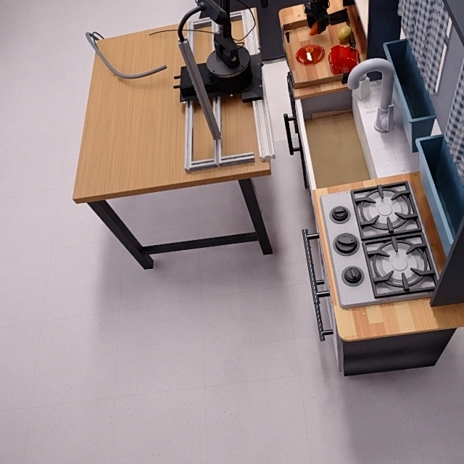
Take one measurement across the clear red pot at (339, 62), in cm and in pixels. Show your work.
True span ~ 8.5 cm
Edge pixels: (328, 60), (358, 60)
Apparent span = 358 - 328 = 30 px
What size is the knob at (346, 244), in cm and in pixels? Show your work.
True span ~ 4.8 cm
Edge pixels: (338, 236), (353, 251)
Apparent span = sqrt((353 - 338)**2 + (251 - 236)**2) = 21 px
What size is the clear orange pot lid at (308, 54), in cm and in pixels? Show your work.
True span ~ 8.4 cm
Edge pixels: (295, 54), (324, 54)
Apparent span = 324 - 295 = 29 px
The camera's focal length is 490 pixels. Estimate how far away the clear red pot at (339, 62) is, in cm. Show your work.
Depth = focal length * true span / apparent span = 490 * 8.5 / 30 = 138.8 cm
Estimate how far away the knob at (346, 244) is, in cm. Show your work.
Depth = focal length * true span / apparent span = 490 * 4.8 / 21 = 112.0 cm
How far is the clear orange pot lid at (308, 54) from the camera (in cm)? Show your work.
Depth = focal length * true span / apparent span = 490 * 8.4 / 29 = 141.9 cm
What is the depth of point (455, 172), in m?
0.959
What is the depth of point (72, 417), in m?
1.601
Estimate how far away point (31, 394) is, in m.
1.669
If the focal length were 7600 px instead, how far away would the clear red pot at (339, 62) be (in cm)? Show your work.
Depth = focal length * true span / apparent span = 7600 * 8.5 / 30 = 2153.3 cm
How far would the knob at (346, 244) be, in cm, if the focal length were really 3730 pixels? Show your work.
Depth = focal length * true span / apparent span = 3730 * 4.8 / 21 = 852.6 cm
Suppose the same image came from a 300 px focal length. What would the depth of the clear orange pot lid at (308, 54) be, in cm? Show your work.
Depth = focal length * true span / apparent span = 300 * 8.4 / 29 = 86.9 cm
